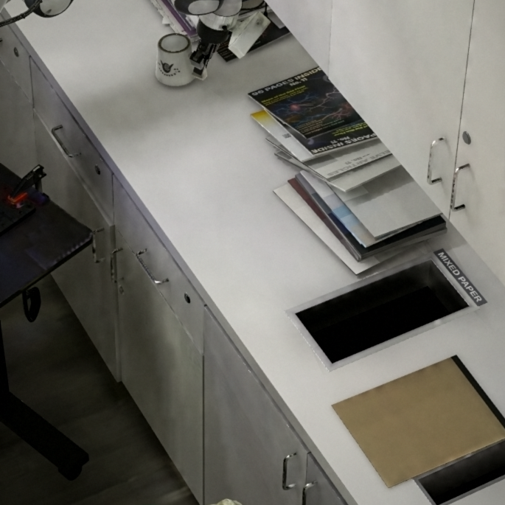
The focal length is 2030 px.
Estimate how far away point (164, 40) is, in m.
4.64
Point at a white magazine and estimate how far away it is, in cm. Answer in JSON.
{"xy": [366, 265], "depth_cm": 427.4}
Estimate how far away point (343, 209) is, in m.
4.32
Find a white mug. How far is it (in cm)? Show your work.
Pixel: (175, 69)
Edge pixels: (171, 33), (184, 84)
Size in pixels = √((184 − 171)² + (84 − 33)²) = 53 px
Real size ≈ 12.1 cm
Depth = focal length × real size ÷ size in pixels = 2030 × 12.1 ÷ 53 = 463.5 cm
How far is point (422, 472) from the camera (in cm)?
390.9
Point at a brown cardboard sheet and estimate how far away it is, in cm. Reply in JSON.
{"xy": [431, 408], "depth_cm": 402.3}
